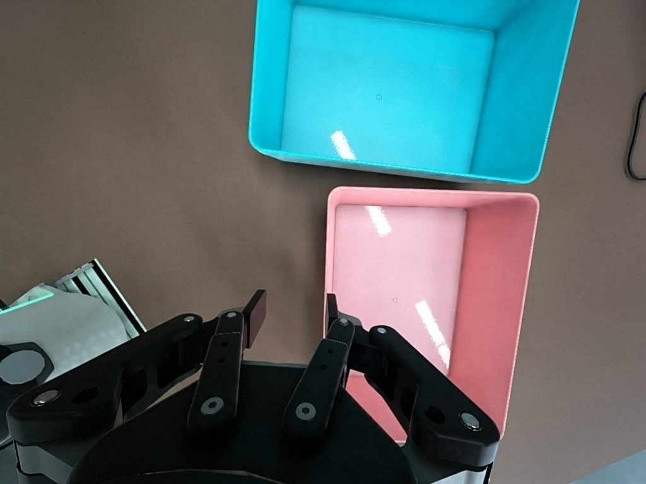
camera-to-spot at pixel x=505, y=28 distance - 30.8 cm
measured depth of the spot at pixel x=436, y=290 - 37.2 cm
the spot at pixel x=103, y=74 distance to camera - 32.5 cm
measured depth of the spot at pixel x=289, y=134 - 33.6 cm
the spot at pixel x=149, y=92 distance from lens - 32.9 cm
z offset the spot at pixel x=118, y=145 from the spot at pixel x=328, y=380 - 26.5 cm
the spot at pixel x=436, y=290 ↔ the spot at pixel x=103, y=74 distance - 59.9 cm
